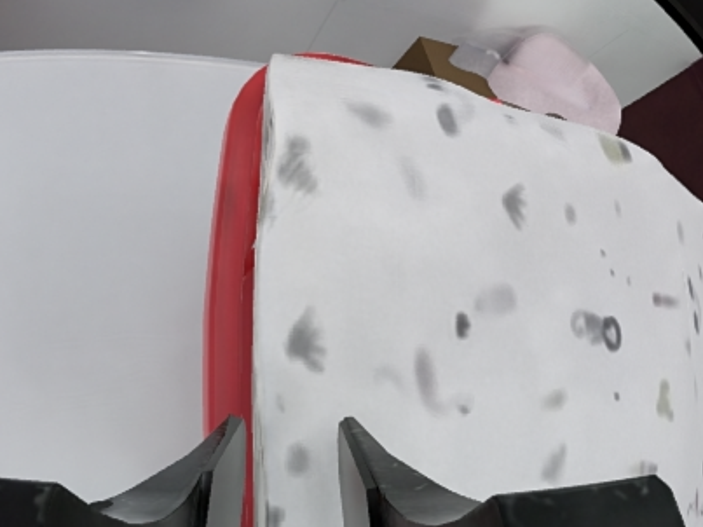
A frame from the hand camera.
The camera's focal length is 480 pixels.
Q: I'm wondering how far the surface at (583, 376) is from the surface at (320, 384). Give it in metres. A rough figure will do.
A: It comes to 0.13m.
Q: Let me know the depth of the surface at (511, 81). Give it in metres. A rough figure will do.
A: The depth is 1.37m.
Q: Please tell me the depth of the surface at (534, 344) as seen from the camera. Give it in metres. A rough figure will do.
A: About 0.20m from the camera.
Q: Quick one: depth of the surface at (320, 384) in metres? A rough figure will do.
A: Approximately 0.16m.
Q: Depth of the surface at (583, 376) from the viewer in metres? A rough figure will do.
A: Around 0.21m.
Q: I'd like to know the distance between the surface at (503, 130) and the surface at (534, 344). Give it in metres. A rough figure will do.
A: It comes to 0.10m.
